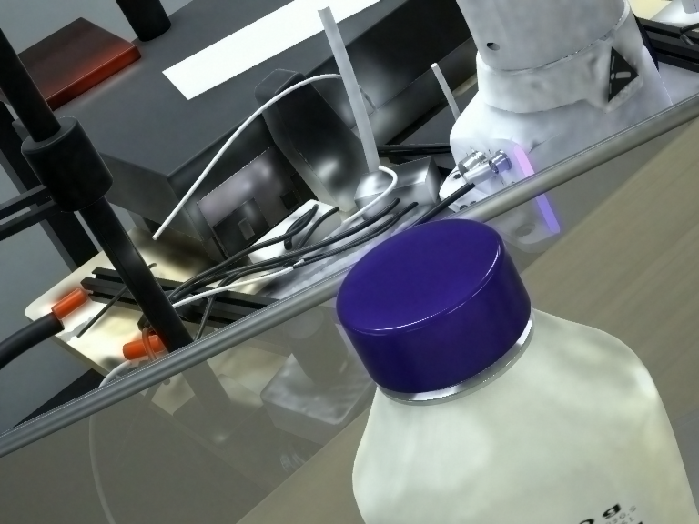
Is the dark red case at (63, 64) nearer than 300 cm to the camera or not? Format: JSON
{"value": true}
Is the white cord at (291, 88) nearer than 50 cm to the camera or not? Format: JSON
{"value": false}
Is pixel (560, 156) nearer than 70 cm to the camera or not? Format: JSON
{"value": false}
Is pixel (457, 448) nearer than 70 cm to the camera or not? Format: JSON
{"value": true}
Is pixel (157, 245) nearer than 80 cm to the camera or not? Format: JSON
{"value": false}
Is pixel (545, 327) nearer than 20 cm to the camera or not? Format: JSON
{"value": false}
